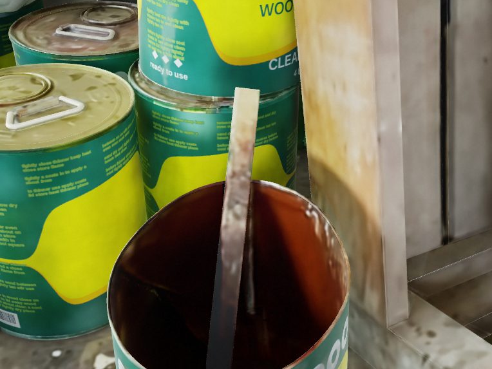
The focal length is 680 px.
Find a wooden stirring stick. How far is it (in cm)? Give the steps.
Location: (223, 271)
Edges: (220, 227), (245, 230)
Size in the image = sqrt((245 - 220)^2 + (230 - 227)^2) = 25 px
Physical size ≈ 1.8 cm
Distance = focal length * physical size / size in the image = 680 * 1.8 / 25 = 49.0 cm
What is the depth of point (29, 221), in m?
0.56
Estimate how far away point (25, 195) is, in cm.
54.8
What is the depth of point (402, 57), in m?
0.59
